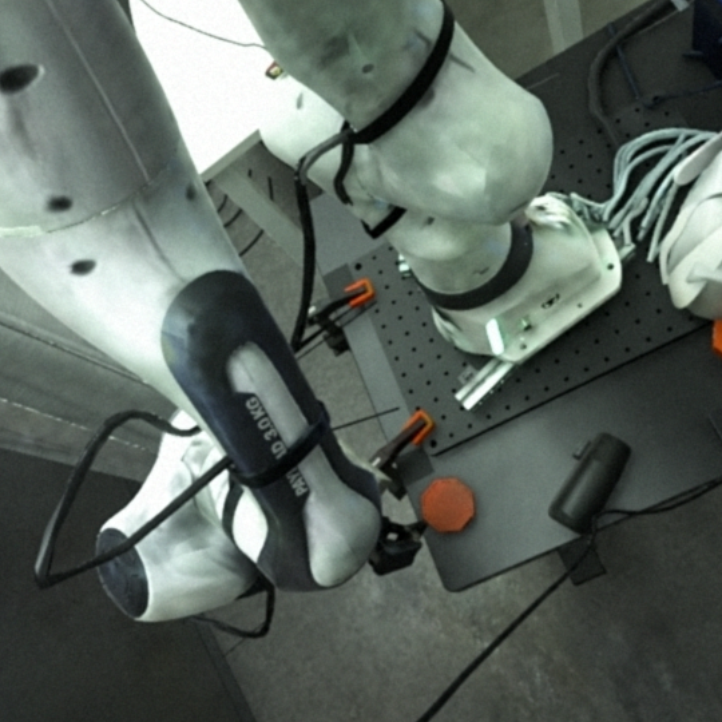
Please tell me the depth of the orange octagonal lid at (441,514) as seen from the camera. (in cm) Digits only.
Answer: 86.2
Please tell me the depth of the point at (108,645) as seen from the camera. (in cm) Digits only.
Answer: 193.2
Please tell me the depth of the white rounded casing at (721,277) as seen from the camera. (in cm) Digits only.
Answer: 72.7
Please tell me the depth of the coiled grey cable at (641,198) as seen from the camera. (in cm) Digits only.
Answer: 85.4
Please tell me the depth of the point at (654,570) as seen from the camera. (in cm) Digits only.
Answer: 148.7
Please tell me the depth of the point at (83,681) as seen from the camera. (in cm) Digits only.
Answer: 192.7
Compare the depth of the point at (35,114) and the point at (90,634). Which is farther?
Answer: point at (90,634)
